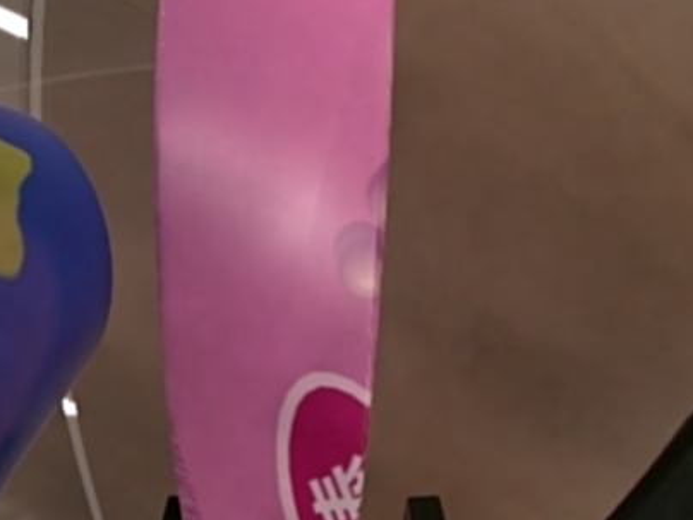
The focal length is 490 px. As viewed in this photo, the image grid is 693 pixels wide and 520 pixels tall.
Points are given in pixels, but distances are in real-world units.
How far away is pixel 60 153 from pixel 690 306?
266 millimetres

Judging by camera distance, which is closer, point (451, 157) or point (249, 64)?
point (249, 64)

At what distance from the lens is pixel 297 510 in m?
0.072

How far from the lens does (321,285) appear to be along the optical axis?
65mm

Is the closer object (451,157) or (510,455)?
(451,157)

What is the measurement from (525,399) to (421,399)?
0.052m

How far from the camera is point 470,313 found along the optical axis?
8.03 inches

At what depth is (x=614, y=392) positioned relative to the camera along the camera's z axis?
21.8 cm

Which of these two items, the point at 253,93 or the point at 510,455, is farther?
the point at 510,455

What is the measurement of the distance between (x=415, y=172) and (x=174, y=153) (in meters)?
0.140

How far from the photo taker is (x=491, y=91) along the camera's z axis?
185 millimetres

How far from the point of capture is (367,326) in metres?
0.066

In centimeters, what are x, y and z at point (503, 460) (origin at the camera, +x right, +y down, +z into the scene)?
(7.9, 9.7, 22.2)

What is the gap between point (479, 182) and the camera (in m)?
0.193

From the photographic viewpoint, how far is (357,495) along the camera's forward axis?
7.2 centimetres

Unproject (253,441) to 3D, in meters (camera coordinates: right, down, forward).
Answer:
(-0.014, 0.027, 0.070)

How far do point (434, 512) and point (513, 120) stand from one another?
15.4cm
